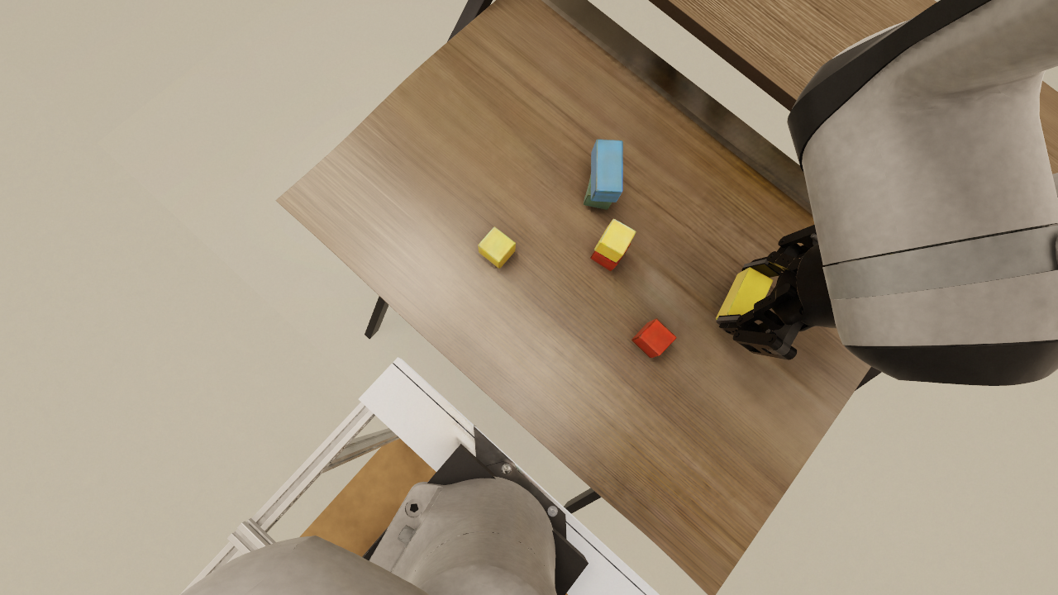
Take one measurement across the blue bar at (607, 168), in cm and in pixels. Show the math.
Real size ~ 6.5 cm
Edge pixels: (607, 139), (607, 201)
Apparent size = 201 - 139 = 62 px
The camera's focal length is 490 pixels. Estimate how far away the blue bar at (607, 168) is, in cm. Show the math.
Distance = focal length * real size / apparent size = 490 * 6.5 / 62 = 51.4 cm
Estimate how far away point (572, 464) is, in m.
0.512
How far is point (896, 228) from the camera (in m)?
0.224
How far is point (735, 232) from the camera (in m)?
0.579
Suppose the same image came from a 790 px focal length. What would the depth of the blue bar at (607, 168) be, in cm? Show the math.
Distance = focal length * real size / apparent size = 790 * 6.5 / 62 = 82.8 cm
